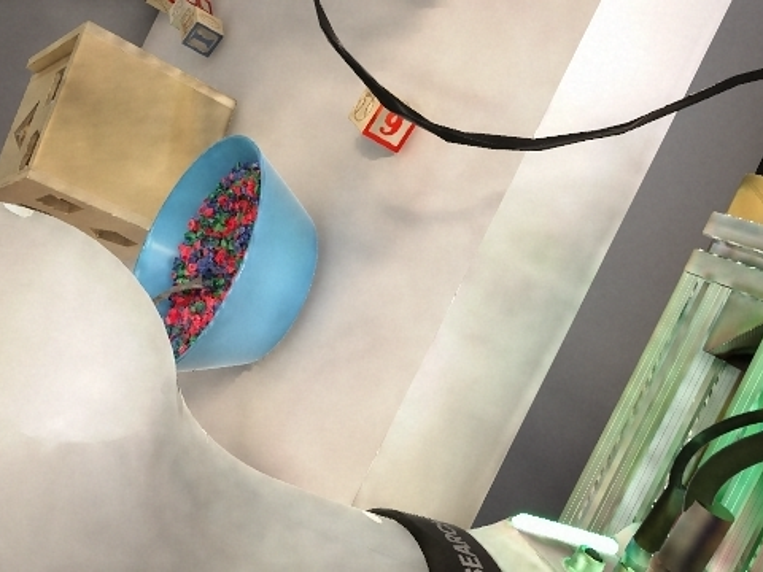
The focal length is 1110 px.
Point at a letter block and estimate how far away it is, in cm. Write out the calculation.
Location: (204, 35)
Edge pixels: (184, 22), (219, 42)
Apparent size = sqrt((219 - 184)^2 + (42 - 22)^2) = 40 px
True size ≈ 3.9 cm
Depth = focal length * true size / apparent size = 1110 * 3.9 / 40 = 108.2 cm
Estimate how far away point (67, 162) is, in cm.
87.4
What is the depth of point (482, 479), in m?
0.667
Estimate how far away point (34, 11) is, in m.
1.185
